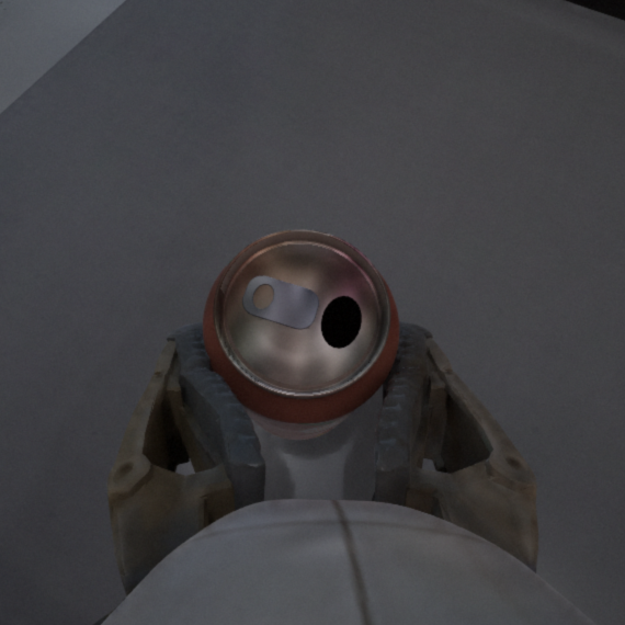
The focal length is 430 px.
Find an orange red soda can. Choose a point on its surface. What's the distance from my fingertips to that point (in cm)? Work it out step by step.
Where the fingertips would meet: pixel (297, 336), depth ≈ 18.8 cm
Orange red soda can: pixel (285, 343), depth ≈ 13.3 cm
Forward = object depth − fingertip depth = 13.3 − 18.8 = -5.5 cm
Right of the fingertips ≈ -0.6 cm
Down from the fingertips ≈ -0.6 cm
Straight-line distance = √(forward² + right² + down²) = √((-5.5)² + (-0.6)² + (-0.6)²) = 5.6 cm
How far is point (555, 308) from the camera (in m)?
0.288
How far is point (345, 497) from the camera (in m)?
0.244
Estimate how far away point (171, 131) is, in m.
0.350
